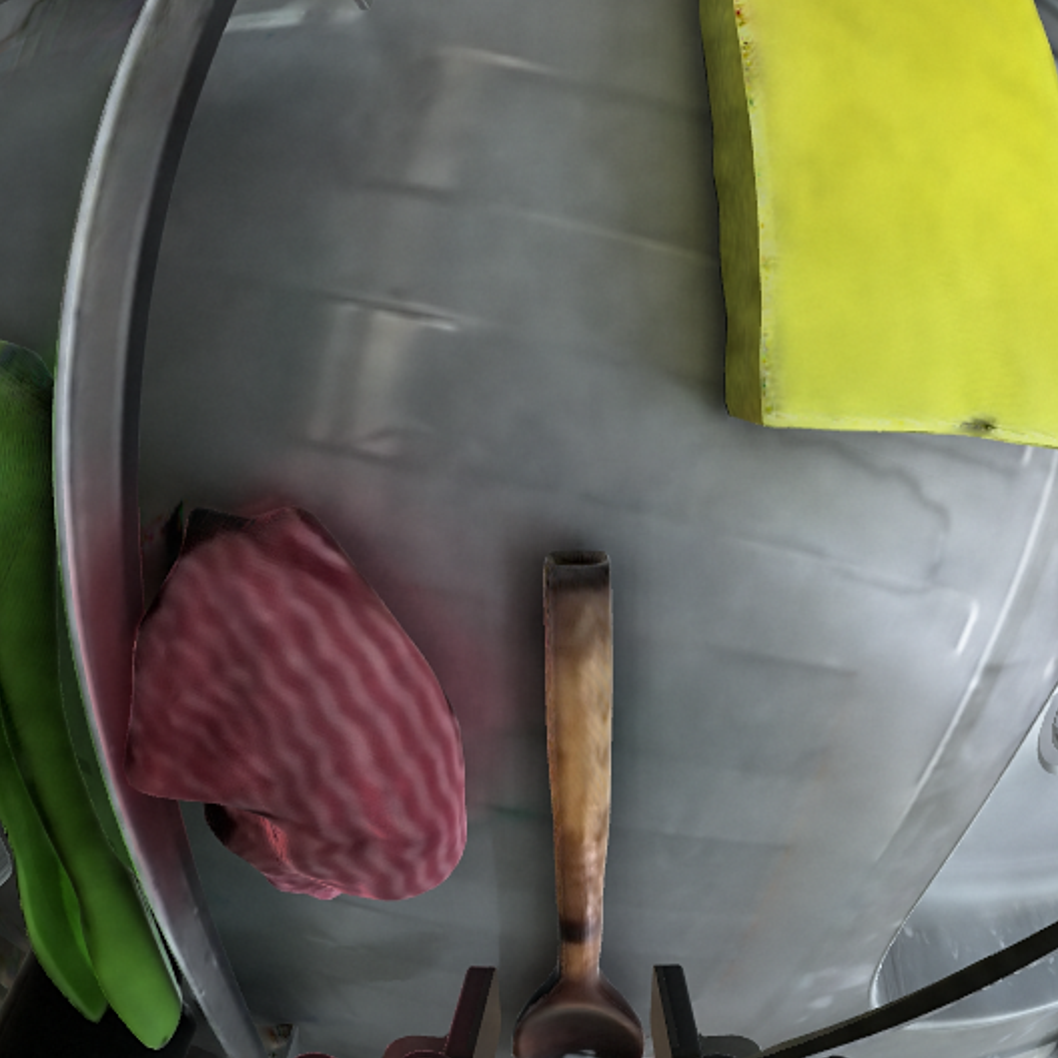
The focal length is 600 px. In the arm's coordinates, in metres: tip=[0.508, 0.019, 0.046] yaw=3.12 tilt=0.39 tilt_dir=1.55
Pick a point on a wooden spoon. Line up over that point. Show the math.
Wooden spoon: pixel (596, 1044)
Going straight down, the gripper lands at: (576, 908)
Gap right in the picture ≈ 0.007 m
Gap up in the picture ≈ -0.108 m
Picture right, in the arm's axes = (cos(yaw), sin(yaw)) = (cos(3.12), sin(3.12)) = (-1.000, 0.022)
Picture up, in the arm's axes = (-sin(yaw), cos(yaw)) = (-0.022, -1.000)
Move = gap right * picture right + gap up * picture up = 0.007 * (-1.000, 0.022) + (-0.108) * (-0.022, -1.000) = (-0.005, 0.108) m
Goal = tip + move = (0.508, 0.019) + (-0.005, 0.108) = (0.503, 0.127) m
Length of the move = sqrt((-0.005)^2 + 0.108^2) = 0.108 m
Lined up before the move (within 0.02 m)? 0.108 >= 0.02, so no
